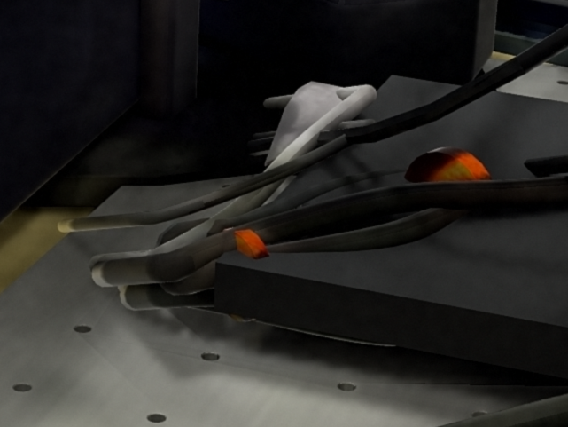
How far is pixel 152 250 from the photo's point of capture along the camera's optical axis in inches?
23.99

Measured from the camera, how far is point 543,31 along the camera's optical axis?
86.1cm

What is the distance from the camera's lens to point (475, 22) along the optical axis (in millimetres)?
802

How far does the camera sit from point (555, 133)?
2.282ft

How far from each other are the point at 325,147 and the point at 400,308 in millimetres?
71

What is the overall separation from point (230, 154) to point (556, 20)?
0.174m

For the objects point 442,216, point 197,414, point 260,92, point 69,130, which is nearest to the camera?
point 197,414

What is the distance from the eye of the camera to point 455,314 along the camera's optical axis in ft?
1.883

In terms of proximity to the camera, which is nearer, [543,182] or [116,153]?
[543,182]

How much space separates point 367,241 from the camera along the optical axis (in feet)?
1.982

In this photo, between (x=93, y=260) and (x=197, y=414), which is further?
(x=93, y=260)

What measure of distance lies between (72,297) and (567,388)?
15.0 cm

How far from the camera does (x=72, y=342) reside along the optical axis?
0.615m

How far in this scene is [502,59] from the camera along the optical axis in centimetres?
86.0

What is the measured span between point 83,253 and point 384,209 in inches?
4.22

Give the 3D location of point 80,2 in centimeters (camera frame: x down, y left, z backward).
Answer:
(-6.9, 6.7, -70.4)

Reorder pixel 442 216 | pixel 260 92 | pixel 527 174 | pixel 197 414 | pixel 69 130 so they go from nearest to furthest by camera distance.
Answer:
pixel 197 414 < pixel 442 216 < pixel 527 174 < pixel 69 130 < pixel 260 92

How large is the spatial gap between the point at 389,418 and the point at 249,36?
0.271 meters

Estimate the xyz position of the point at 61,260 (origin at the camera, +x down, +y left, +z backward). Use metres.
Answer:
(0.015, 0.069, -0.665)

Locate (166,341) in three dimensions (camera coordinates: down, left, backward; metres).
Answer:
(0.037, 0.034, -0.619)

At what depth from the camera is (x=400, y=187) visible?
62.0cm

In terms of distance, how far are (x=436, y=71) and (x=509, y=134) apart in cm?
11.4

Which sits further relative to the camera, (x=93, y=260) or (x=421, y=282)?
(x=93, y=260)
